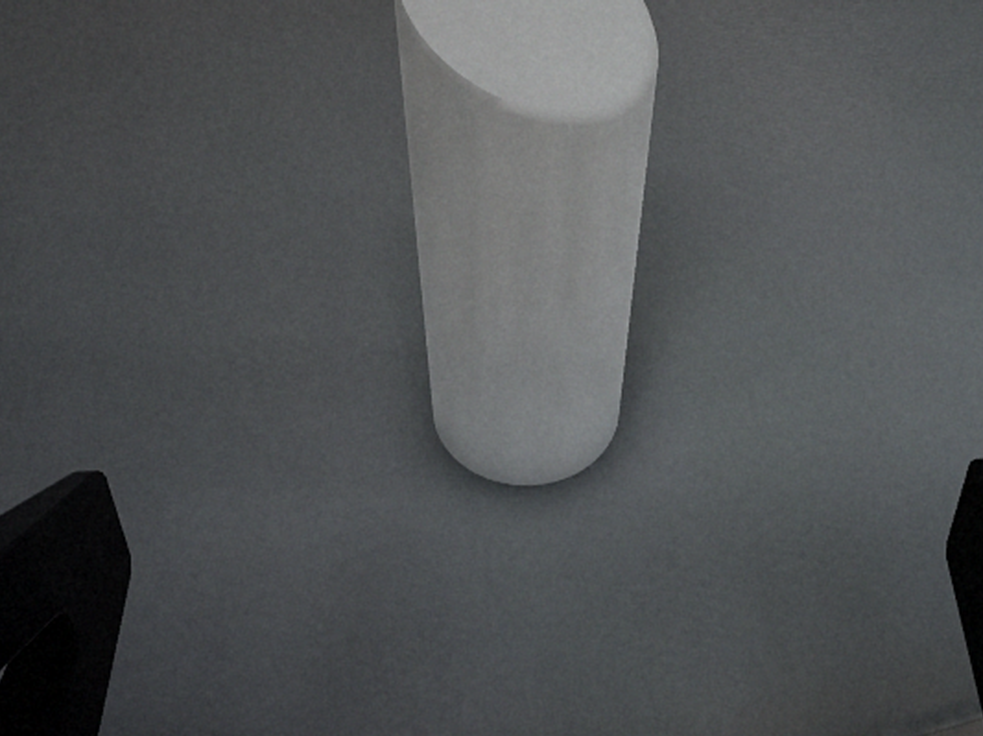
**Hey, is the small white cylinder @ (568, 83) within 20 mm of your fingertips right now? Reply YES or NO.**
NO.

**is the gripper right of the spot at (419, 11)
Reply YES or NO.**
YES.

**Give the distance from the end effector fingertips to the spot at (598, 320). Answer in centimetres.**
5.3 cm.

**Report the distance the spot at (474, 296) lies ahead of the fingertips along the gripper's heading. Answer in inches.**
1.9 in.

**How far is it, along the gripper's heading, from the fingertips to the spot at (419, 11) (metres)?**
0.046 m.

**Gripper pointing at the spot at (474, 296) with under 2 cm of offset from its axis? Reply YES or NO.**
YES.

